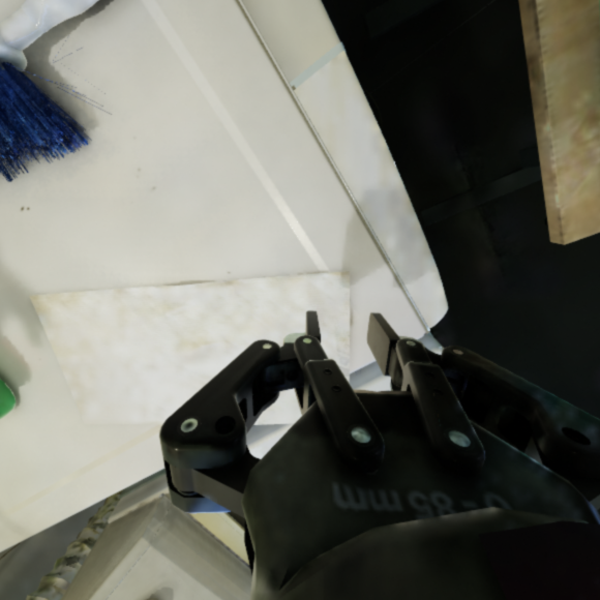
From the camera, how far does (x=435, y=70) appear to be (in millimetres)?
952

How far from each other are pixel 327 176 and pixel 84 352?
10.70 inches

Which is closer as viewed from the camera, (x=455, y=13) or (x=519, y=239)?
(x=455, y=13)

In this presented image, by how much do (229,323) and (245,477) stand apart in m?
0.17

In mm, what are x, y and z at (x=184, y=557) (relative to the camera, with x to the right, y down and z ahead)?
(-188, 407, 432)

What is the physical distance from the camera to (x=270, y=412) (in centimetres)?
26.0

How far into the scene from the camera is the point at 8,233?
202 millimetres

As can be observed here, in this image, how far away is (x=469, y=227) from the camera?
1167 mm

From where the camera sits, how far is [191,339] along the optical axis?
9.22 inches

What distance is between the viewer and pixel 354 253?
0.20 meters

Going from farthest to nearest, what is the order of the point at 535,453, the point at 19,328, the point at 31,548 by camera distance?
the point at 31,548
the point at 19,328
the point at 535,453

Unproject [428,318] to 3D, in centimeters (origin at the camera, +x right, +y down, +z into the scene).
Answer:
(10.8, 1.3, 22.3)

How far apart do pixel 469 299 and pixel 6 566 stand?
1.72 metres

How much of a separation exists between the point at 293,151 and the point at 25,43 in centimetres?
17.3

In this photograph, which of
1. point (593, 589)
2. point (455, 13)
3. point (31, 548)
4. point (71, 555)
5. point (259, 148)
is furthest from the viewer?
point (455, 13)

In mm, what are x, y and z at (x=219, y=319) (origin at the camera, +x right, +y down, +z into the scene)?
(-72, 15, 226)

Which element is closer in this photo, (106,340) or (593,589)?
(593,589)

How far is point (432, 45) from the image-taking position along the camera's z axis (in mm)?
923

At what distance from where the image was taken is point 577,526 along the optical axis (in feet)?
0.11

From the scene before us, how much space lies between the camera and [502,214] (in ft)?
3.76

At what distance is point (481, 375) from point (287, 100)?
0.632 ft

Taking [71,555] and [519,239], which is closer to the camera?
[71,555]

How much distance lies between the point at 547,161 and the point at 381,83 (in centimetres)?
86.4
